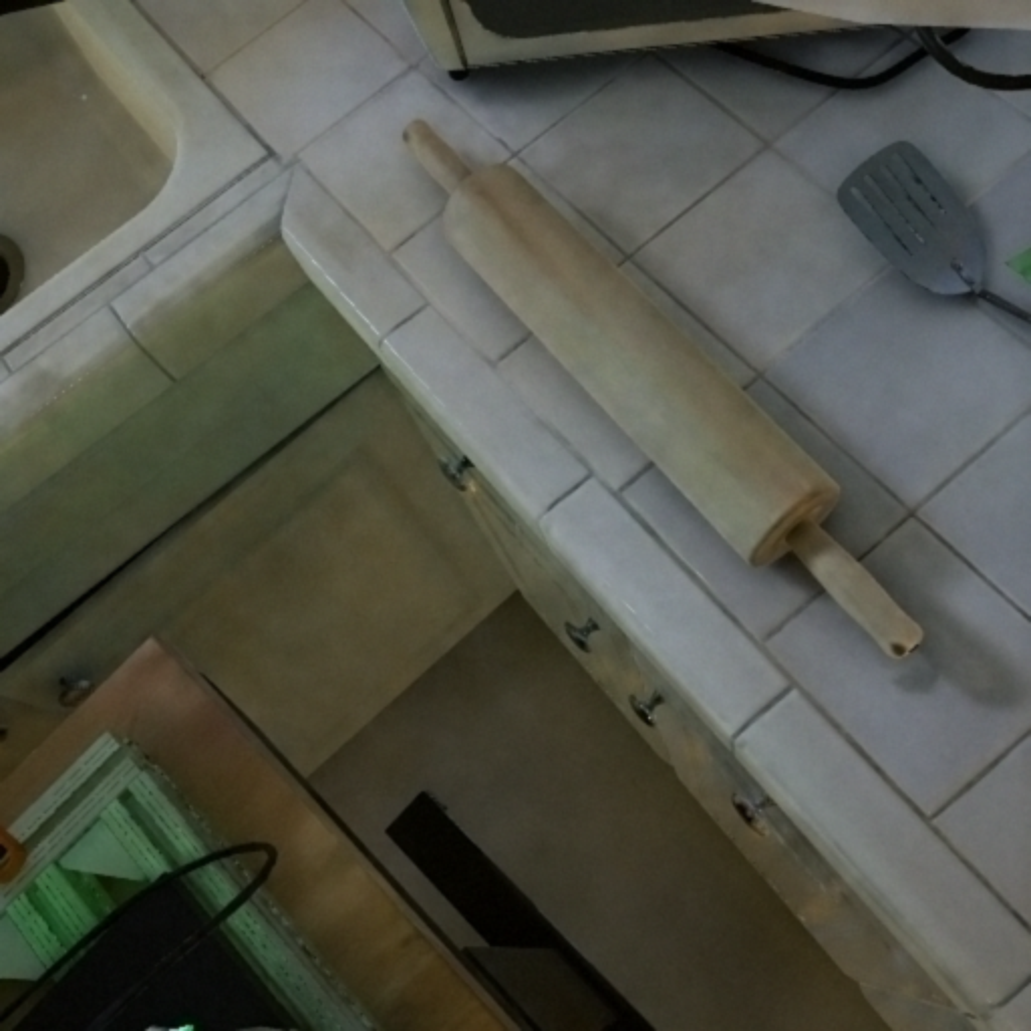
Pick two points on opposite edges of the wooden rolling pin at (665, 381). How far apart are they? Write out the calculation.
Actual size ≈ 5.7 cm
Edges: (621, 426), (699, 348)
Size in pixels = sqrt((699 - 621)^2 + (426 - 348)^2) = 110 px
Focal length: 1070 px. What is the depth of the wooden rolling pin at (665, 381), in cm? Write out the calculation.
Depth = focal length * actual size / size in pixels = 1070 * 5.7 / 110 = 55.4 cm
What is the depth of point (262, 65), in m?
0.76
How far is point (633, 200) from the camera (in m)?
0.65
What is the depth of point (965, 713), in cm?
50.6
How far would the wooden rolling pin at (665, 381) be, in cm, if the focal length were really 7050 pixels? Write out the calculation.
Depth = focal length * actual size / size in pixels = 7050 * 5.7 / 110 = 365.3 cm
